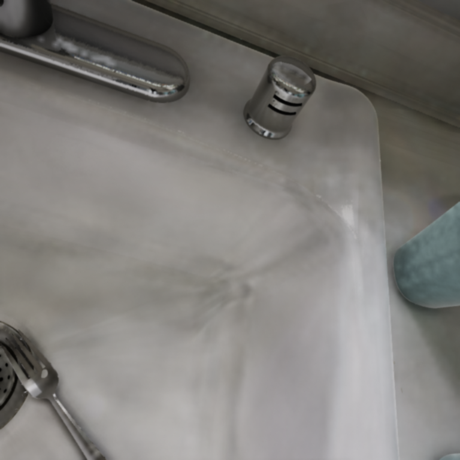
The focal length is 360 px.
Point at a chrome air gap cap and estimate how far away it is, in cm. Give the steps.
Position in the image: (271, 99)
Endpoints: (258, 85), (301, 110)
Apparent span = sqrt((301 - 258)^2 + (110 - 85)^2) = 50 px
True span: about 4.0 cm
Distance from the camera = focal length * true span / apparent span = 360 * 4.0 / 50 = 28.8 cm
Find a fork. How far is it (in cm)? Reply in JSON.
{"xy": [35, 388], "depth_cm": 34.5}
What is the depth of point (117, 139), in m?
0.278
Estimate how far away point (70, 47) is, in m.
0.268
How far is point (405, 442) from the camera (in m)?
0.245
